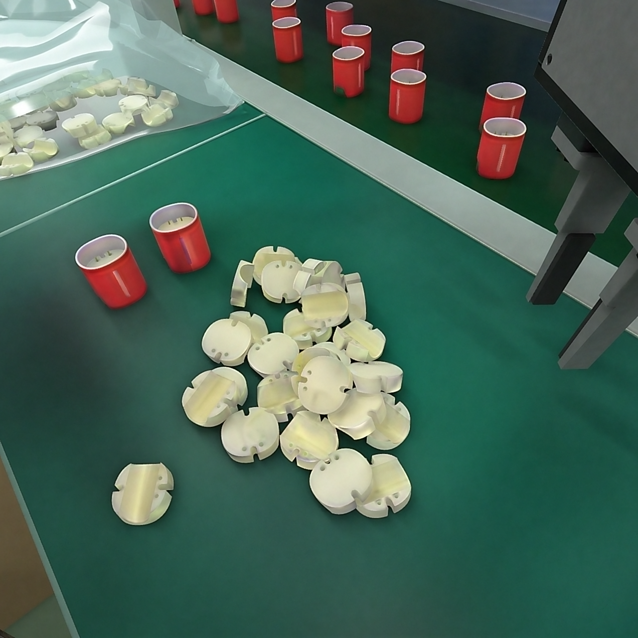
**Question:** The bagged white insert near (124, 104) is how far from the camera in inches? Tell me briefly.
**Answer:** I'd estimate 17.5 inches.

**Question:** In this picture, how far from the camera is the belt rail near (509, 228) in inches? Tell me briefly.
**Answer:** Looks like 12.8 inches.

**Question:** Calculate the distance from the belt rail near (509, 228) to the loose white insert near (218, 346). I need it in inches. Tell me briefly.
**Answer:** It's about 8.2 inches.

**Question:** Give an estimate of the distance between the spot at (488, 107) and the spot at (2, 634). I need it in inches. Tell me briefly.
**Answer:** It comes to 32.8 inches.

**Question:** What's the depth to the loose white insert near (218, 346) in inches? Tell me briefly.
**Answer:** The camera is 10.5 inches from the loose white insert near (218, 346).

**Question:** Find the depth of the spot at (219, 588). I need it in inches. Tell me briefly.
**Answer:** 7.8 inches, roughly.

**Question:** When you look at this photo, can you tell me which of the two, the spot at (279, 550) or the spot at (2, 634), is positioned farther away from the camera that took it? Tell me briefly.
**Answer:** Probably the spot at (2, 634).

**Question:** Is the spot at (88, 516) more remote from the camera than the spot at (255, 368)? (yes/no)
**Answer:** no

